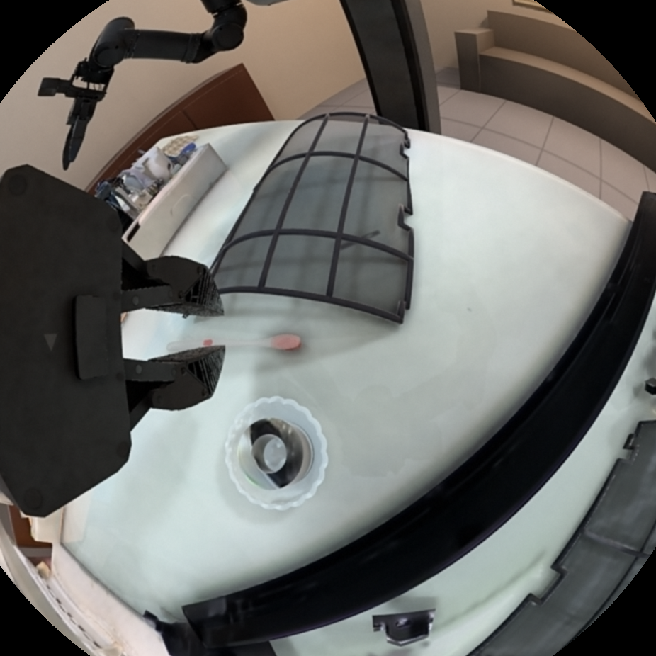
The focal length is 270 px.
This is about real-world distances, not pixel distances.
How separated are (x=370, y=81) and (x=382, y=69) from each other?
0.058m

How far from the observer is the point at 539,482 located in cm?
9.8

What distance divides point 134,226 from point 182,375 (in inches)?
13.65

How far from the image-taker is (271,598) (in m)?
0.127

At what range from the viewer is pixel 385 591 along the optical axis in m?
0.100

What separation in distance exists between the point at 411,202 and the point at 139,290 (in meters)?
0.258

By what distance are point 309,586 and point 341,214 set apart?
29.1cm

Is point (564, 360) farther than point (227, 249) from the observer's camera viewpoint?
No

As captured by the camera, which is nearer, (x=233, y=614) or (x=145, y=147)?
(x=233, y=614)

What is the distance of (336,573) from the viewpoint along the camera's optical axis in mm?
128

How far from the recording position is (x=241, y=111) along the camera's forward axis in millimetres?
1369

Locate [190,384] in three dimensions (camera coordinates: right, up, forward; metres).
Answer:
(-0.071, -0.029, 0.126)

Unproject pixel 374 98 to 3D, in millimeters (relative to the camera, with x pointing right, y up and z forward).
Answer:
(121, 583, 515)

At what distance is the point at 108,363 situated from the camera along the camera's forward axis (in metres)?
0.059

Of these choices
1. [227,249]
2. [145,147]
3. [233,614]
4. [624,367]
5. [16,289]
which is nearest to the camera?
[16,289]

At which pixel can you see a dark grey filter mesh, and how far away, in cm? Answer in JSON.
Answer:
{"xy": [322, 175], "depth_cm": 24.4}

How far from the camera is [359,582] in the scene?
115 mm

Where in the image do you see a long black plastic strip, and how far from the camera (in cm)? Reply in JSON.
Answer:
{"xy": [293, 610], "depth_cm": 11.4}

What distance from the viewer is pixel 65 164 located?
33.1 centimetres
